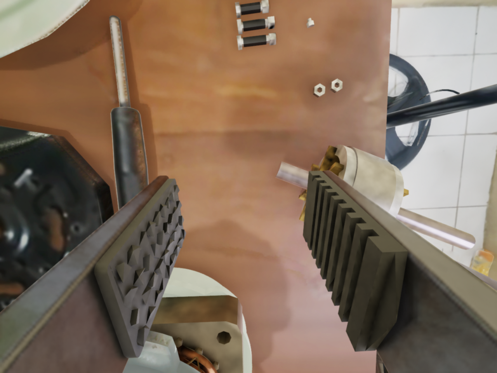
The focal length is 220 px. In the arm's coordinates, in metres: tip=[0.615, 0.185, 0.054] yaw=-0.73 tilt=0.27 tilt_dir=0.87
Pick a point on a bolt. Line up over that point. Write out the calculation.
Bolt: pixel (269, 40)
Spot straight below the gripper: (244, 181)
Error right in the picture ~ 0.018 m
Error up in the picture ~ 0.088 m
Picture right, in the arm's axes = (cos(yaw), sin(yaw)) = (cos(-0.73), sin(-0.73)) = (0.745, -0.667)
Picture up, in the arm's axes = (-sin(yaw), cos(yaw)) = (0.667, 0.745)
Move = error right * picture right + error up * picture up = 0.018 * (0.745, -0.667) + 0.088 * (0.667, 0.745) = (0.072, 0.054) m
Target = tip + move = (0.615, 0.185) + (0.072, 0.054) = (0.687, 0.239) m
Distance to move = sqrt(0.072**2 + 0.054**2) = 0.090 m
Lined up before moving (within 0.02 m)? 0.090 >= 0.02, so no
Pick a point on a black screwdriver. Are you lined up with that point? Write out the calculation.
Black screwdriver: pixel (128, 162)
Spot straight below the gripper: (244, 181)
Error right in the picture ~ -0.069 m
Error up in the picture ~ 0.014 m
Picture right, in the arm's axes = (cos(yaw), sin(yaw)) = (cos(-0.73), sin(-0.73)) = (0.745, -0.667)
Picture up, in the arm's axes = (-sin(yaw), cos(yaw)) = (0.667, 0.745)
Move = error right * picture right + error up * picture up = -0.069 * (0.745, -0.667) + 0.014 * (0.667, 0.745) = (-0.042, 0.056) m
Target = tip + move = (0.615, 0.185) + (-0.042, 0.056) = (0.573, 0.241) m
Distance to move = sqrt((-0.042)**2 + 0.056**2) = 0.070 m
Lined up (within 0.02 m)? 0.070 >= 0.02, so no
